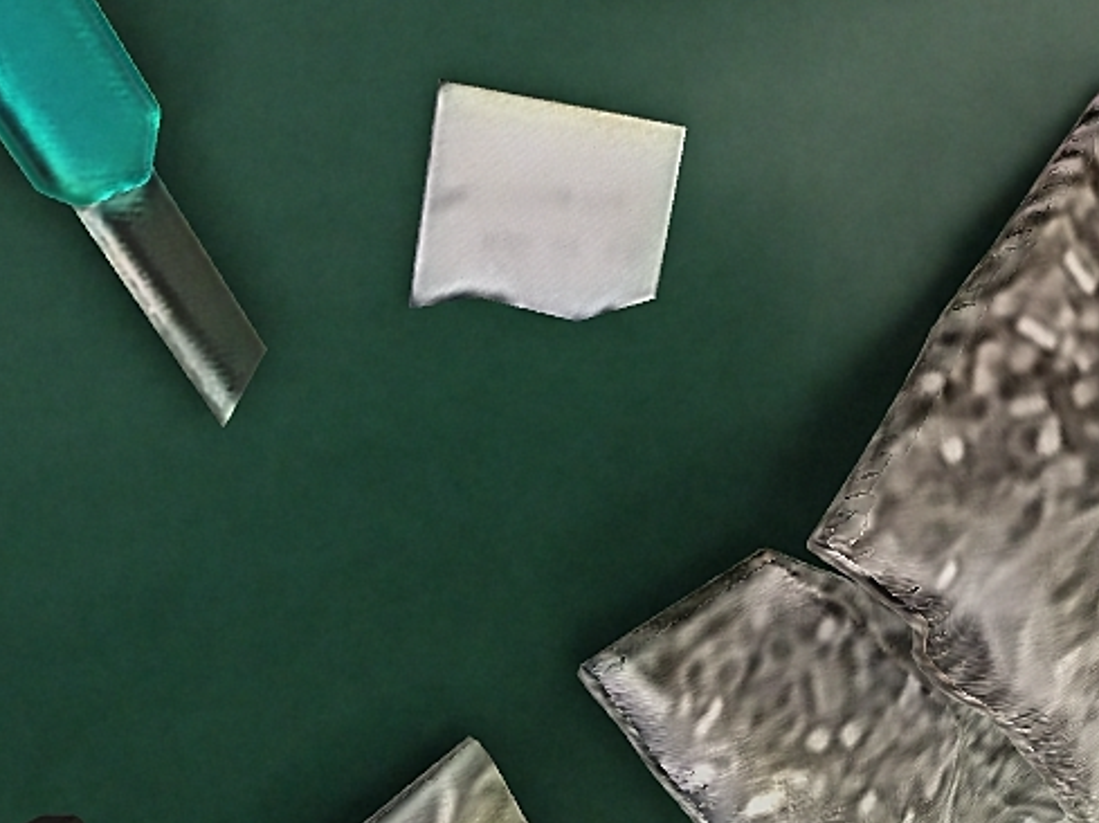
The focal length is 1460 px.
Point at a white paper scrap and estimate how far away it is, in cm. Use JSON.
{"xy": [529, 160], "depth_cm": 30.8}
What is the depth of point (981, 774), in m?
0.473
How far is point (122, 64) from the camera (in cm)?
24.9
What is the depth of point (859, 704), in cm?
40.6
